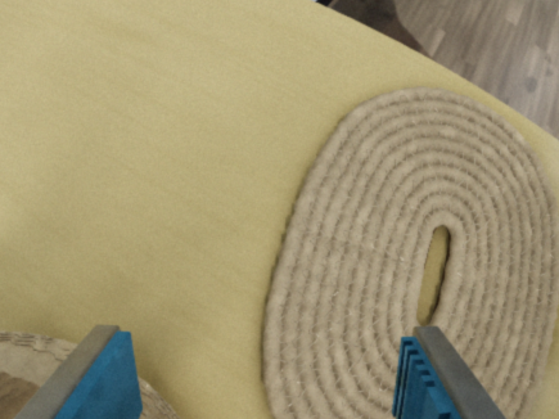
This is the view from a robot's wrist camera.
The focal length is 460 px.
Q1. Operator question: how far should I jog the arm left/right and up/down to center on point (9,117)? Roughly is fine.
A1. left: 17 cm / up: 7 cm

Q2. How much more must the gripper move forward for its fingers to be level with point (162,251)? Roughly is fine.
A2. 13 cm

Q3. Does aligning the hand with point (162,251) involve moving right?
A3. no

Q4. how far forward along the tool axis is point (9,117) relative to the finger tips
Roughly is fine.
A4. 17 cm

